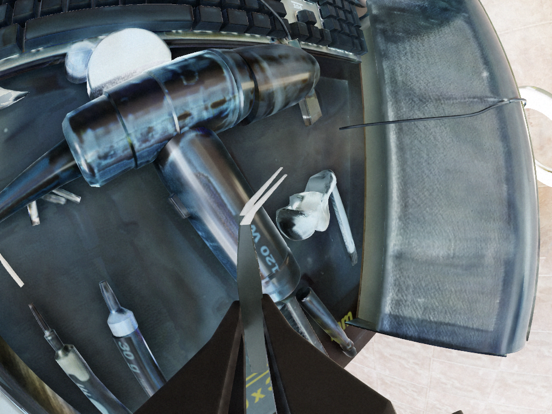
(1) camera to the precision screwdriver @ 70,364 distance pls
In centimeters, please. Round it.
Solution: 9 centimeters.
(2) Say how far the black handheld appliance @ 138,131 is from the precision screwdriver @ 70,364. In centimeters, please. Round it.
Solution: 13 centimeters or so.
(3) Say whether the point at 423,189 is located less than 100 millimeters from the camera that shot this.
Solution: No.
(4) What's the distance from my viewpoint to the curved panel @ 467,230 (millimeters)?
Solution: 171 millimeters from the camera.
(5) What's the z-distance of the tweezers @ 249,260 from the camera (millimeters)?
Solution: The depth is 90 millimeters.
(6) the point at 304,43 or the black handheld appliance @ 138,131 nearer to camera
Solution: The black handheld appliance @ 138,131 is in front.
